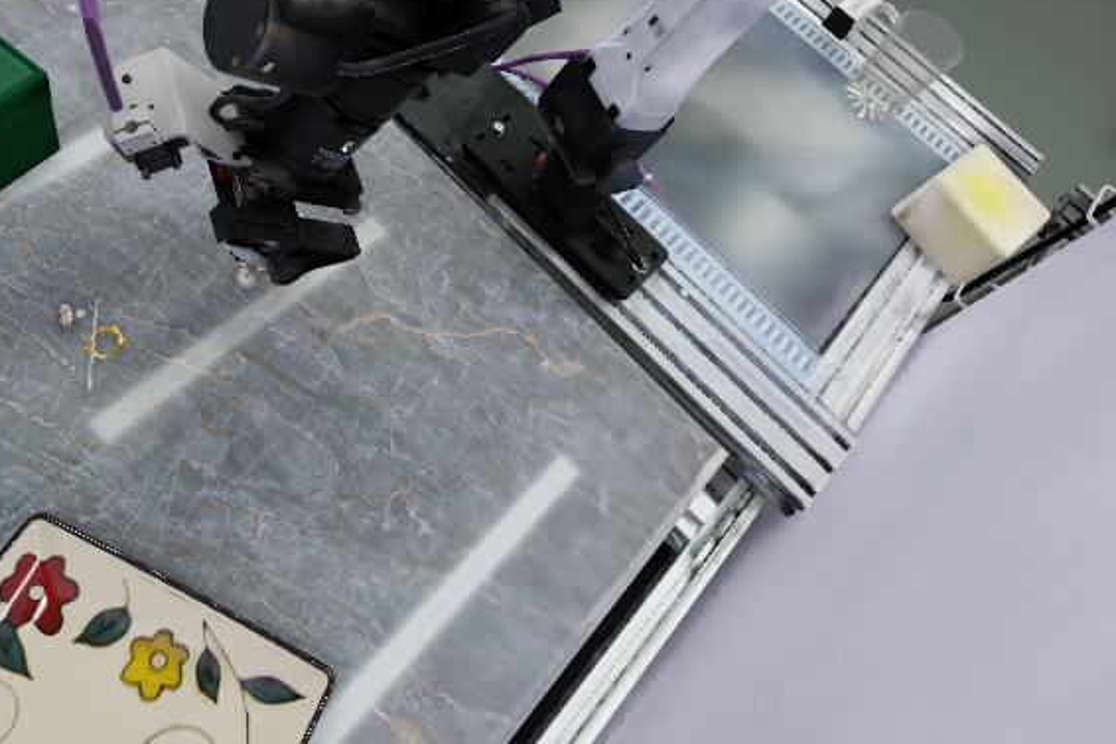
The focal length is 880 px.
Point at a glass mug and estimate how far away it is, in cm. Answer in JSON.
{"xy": [882, 85], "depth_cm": 91.6}
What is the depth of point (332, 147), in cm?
50.3
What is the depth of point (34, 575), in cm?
52.1
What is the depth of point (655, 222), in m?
0.812
